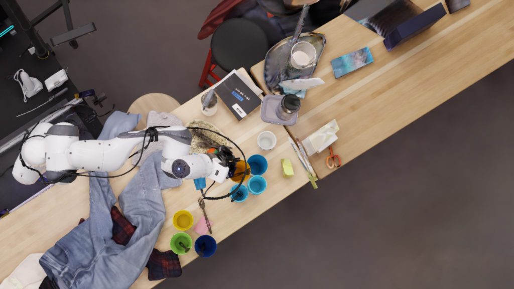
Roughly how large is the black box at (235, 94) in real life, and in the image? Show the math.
Real span: about 18.6 cm
Edges: (224, 80), (251, 112)
Span in the image = sqrt((251 - 224)^2 + (112 - 80)^2) = 42 px
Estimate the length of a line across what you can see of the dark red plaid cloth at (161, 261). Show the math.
Real span: about 11.2 cm
Edges: (160, 251), (164, 278)
Span in the image = sqrt((164 - 160)^2 + (278 - 251)^2) = 27 px
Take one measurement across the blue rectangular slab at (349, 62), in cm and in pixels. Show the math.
Real span: about 19.6 cm
Edges: (332, 70), (370, 53)
Span in the image = sqrt((370 - 332)^2 + (70 - 53)^2) = 42 px
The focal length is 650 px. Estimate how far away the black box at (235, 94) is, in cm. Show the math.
Distance from the camera = focal length * real span / span in the image = 650 * 18.6 / 42 = 287.9 cm
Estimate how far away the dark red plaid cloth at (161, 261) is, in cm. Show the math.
Distance from the camera = focal length * real span / span in the image = 650 * 11.2 / 27 = 269.6 cm
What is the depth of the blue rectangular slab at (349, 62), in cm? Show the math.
Distance from the camera = focal length * real span / span in the image = 650 * 19.6 / 42 = 303.3 cm
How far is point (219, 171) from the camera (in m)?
2.324
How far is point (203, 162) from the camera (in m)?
2.281
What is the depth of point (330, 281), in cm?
379.4
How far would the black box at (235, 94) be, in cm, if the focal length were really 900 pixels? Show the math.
Distance from the camera = focal length * real span / span in the image = 900 * 18.6 / 42 = 398.6 cm
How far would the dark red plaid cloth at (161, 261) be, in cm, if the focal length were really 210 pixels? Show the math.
Distance from the camera = focal length * real span / span in the image = 210 * 11.2 / 27 = 87.1 cm
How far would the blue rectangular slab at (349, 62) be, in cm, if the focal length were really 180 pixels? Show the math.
Distance from the camera = focal length * real span / span in the image = 180 * 19.6 / 42 = 84.0 cm
